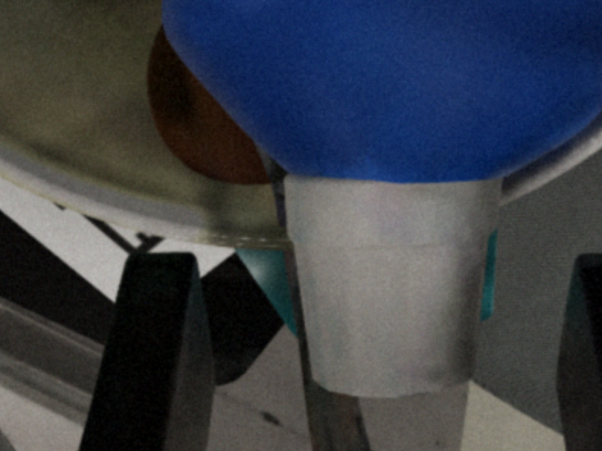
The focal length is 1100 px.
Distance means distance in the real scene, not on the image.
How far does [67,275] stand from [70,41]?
142mm

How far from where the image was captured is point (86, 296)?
1.000ft

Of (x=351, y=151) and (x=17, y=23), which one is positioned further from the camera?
(x=17, y=23)

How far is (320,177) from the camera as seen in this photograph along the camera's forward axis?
0.382ft

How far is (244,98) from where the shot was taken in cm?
11.2

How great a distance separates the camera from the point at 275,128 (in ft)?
0.37

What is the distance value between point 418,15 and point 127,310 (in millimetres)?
40

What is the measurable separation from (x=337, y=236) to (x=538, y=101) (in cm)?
2.5

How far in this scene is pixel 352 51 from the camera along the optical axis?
0.340ft

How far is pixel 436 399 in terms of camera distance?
0.98m

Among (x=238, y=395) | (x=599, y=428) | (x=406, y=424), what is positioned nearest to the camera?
(x=599, y=428)

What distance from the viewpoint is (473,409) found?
131.3 cm

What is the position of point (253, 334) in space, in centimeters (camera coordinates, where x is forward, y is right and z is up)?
(29.6, -1.3, -2.9)

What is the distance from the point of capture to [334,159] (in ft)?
0.37

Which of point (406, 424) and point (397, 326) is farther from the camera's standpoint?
point (406, 424)

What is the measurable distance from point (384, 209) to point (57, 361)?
29.56 inches

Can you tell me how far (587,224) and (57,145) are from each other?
49.2cm

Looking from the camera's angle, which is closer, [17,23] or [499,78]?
[499,78]

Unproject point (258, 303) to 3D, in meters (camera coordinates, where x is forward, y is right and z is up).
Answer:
(0.290, -0.011, -0.021)

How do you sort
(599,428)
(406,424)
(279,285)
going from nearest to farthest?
(599,428) → (279,285) → (406,424)

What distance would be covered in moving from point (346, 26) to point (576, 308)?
0.124ft

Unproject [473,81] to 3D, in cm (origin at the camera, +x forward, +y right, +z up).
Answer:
(10.6, 1.7, 1.4)

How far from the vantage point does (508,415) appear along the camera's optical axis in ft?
4.29
